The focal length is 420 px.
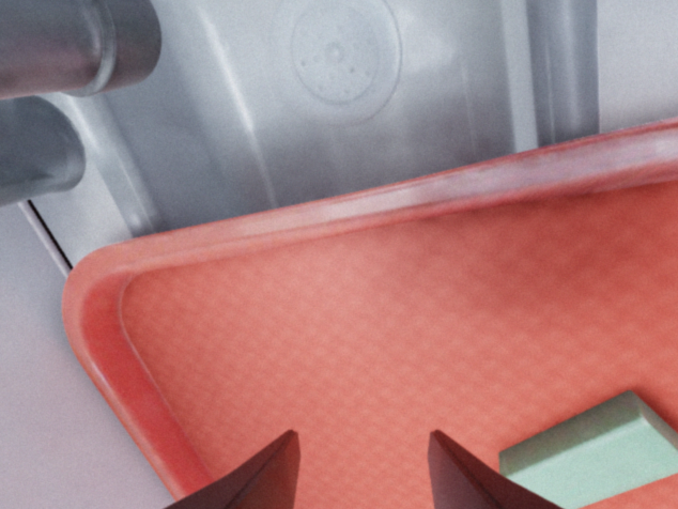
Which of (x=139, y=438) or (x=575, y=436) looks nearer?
(x=575, y=436)

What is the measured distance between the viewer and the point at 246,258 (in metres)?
0.17

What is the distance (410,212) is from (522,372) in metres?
0.08

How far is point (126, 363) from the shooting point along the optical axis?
215 millimetres

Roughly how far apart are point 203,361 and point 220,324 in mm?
28

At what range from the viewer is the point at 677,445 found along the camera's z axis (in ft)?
0.47

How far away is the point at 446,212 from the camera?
135mm

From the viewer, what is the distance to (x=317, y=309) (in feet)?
0.57

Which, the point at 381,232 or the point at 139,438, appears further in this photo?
the point at 139,438

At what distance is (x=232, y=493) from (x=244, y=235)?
9.1 cm

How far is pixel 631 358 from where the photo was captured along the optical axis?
143 mm

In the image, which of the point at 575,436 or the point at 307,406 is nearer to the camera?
the point at 575,436

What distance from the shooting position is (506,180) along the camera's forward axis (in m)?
0.11

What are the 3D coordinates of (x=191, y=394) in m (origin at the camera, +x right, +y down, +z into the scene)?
(-0.074, 0.071, 0.221)

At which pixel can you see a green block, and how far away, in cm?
[572,459], 15.3 cm

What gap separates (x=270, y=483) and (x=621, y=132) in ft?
0.38

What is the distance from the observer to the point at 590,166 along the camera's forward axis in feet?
0.35

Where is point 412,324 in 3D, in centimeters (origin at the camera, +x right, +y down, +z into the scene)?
(2.9, 2.7, 16.3)
